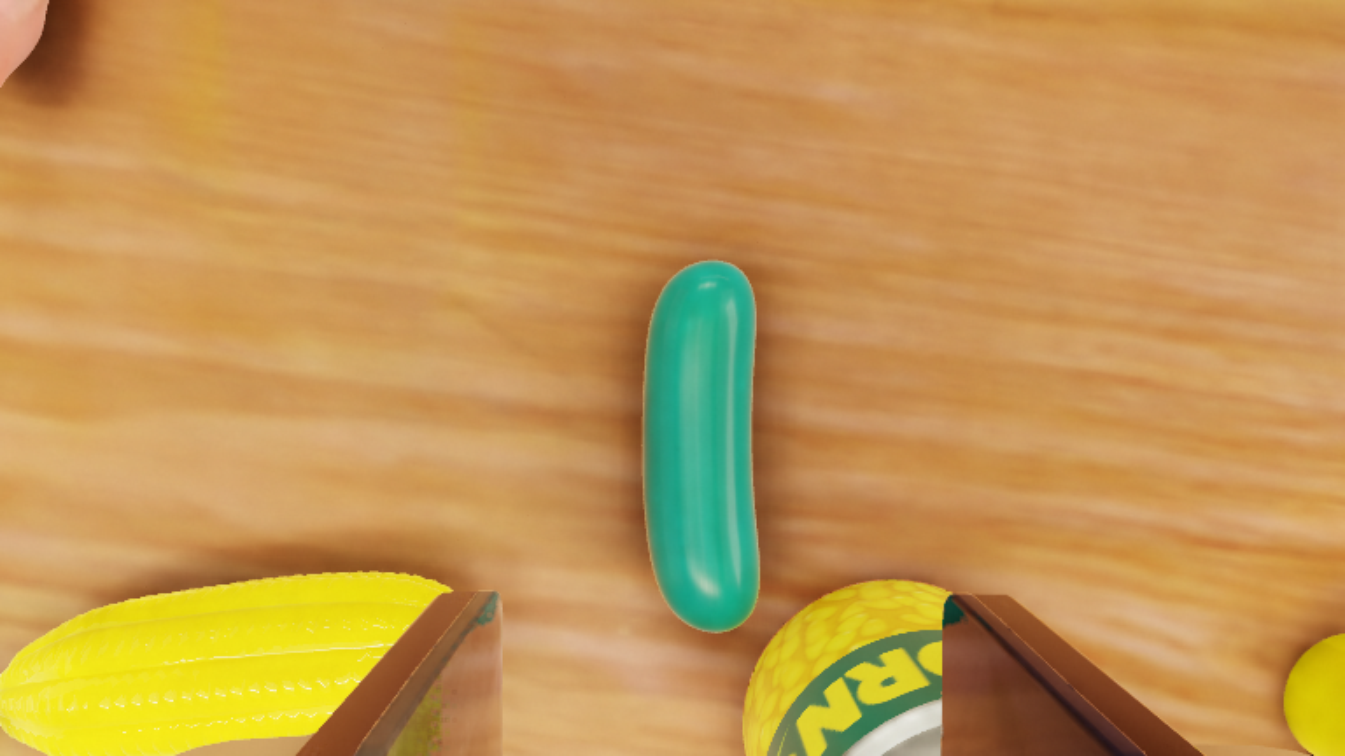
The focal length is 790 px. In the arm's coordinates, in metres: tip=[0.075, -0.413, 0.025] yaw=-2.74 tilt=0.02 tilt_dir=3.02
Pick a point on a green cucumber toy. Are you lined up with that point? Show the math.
Green cucumber toy: at (696, 377)
Where the gripper would land: (694, 534)
Gap right in the image: about 0.001 m
Gap up in the image: about 0.030 m
Image right, in the arm's axes = (cos(yaw), sin(yaw)) = (cos(-2.74), sin(-2.74)) = (-0.920, -0.391)
Image up, in the arm's axes = (-sin(yaw), cos(yaw)) = (0.391, -0.920)
Move = gap right * image right + gap up * image up = 0.001 * (-0.920, -0.391) + 0.030 * (0.391, -0.920) = (0.011, -0.028) m
Goal = tip + move = (0.075, -0.413) + (0.011, -0.028) = (0.086, -0.441) m
Distance to move = sqrt(0.011^2 + (-0.028)^2) = 0.030 m
Lined up (within 0.02 m)? 0.030 >= 0.02, so no
